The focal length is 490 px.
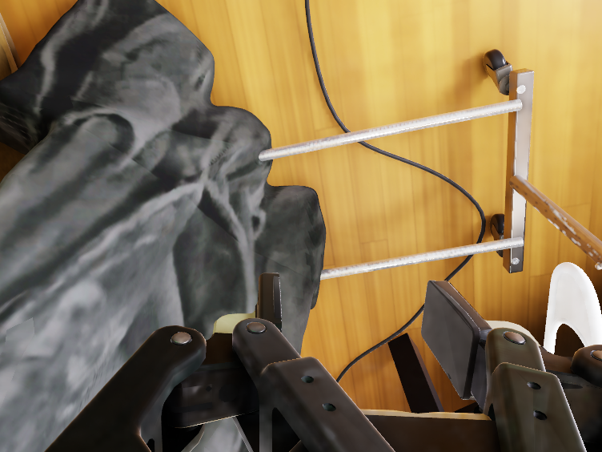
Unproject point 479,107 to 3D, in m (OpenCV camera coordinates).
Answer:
(0.285, -0.190, 0.805)

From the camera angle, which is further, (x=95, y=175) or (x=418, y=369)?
(x=418, y=369)

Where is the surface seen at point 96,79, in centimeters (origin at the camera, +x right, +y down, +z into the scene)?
(-26.4, -18.8, 60.4)

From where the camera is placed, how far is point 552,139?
95.0cm

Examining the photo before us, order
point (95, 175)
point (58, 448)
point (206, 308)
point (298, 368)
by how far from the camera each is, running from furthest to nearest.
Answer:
point (206, 308) > point (95, 175) > point (298, 368) > point (58, 448)

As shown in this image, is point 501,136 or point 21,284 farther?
point 501,136

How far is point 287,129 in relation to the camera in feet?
2.989

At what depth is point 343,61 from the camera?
863 millimetres

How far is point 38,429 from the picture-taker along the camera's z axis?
33.7 centimetres

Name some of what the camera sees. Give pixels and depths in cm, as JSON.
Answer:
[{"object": "metal clothes rack", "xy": [521, 85], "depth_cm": 79.5}, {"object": "white coat hanger", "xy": [579, 310], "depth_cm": 30.5}]

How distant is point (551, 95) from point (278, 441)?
3.185 feet

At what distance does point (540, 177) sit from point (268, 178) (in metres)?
0.525

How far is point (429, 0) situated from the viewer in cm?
82.8

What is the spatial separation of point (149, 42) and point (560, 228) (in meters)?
0.643

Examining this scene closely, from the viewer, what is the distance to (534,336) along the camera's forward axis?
115.6 cm

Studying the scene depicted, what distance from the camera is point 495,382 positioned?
4.18 inches

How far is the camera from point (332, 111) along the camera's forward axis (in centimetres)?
89.2

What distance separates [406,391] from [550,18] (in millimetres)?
723
